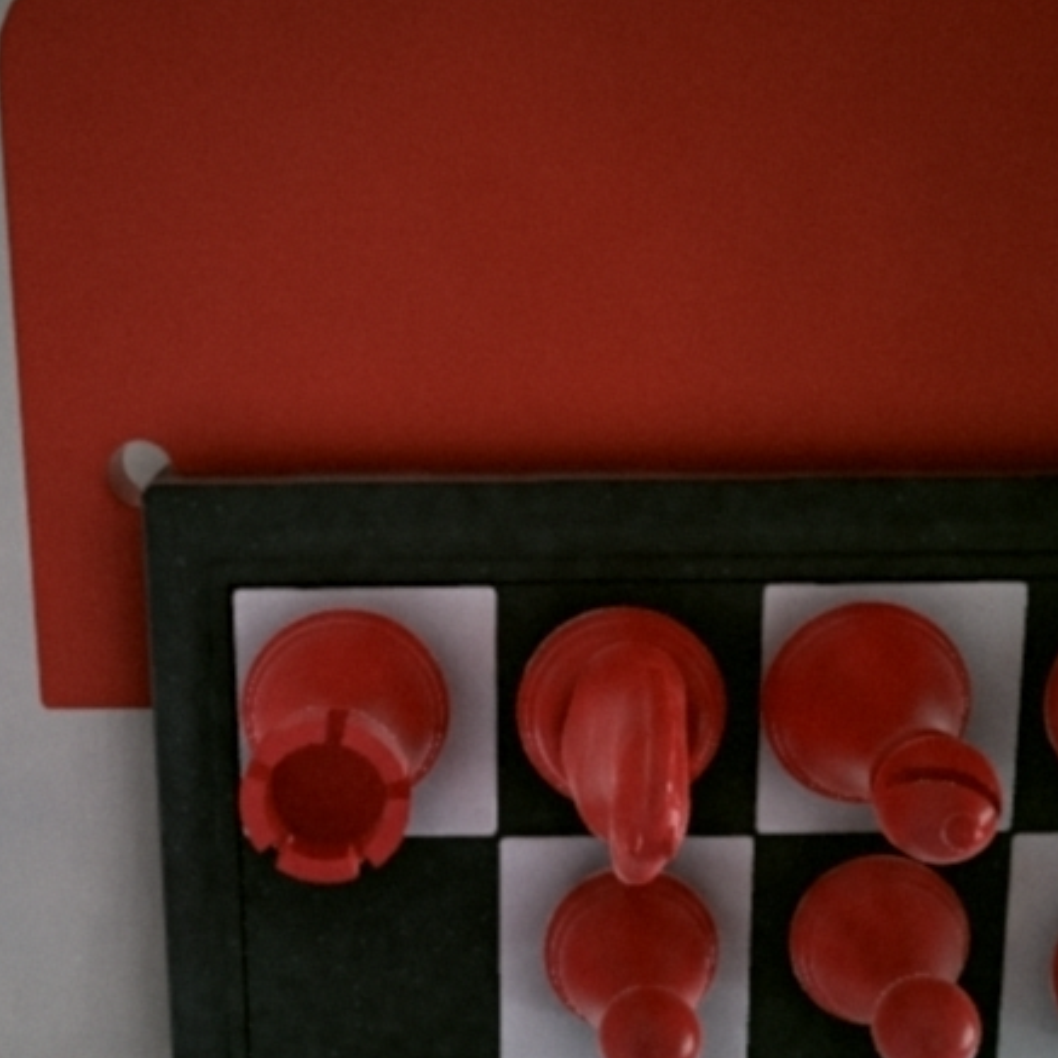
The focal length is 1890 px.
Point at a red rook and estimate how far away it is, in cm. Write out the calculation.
Pixel: (318, 681)
Edge pixels: (246, 744), (444, 744)
Apparent size = 444 - 246 = 198 px
Actual size ≈ 1.6 cm
Distance = focal length · actual size / apparent size = 1890 · 1.6 / 198 = 15.3 cm
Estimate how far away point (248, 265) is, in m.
0.155
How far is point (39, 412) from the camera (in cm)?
15.8
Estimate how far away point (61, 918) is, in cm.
18.0
